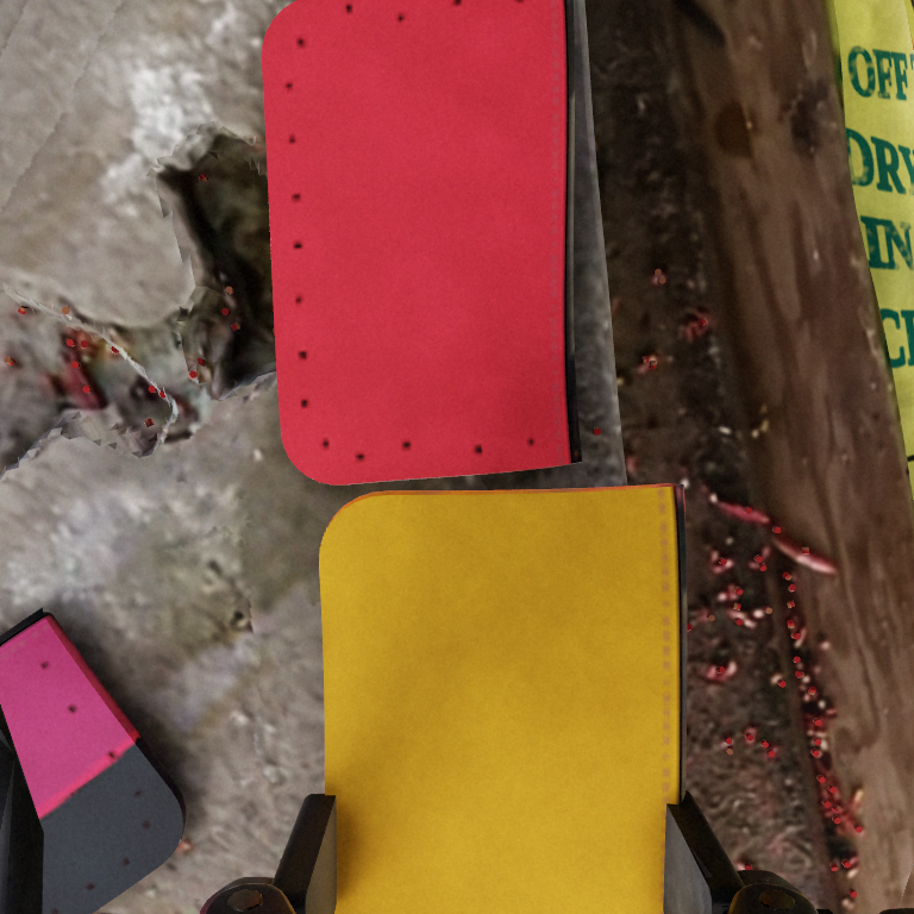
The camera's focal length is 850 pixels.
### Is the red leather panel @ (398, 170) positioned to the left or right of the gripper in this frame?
Left, judging by the image.

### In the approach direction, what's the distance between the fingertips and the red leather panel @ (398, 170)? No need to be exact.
Roughly 1 in.

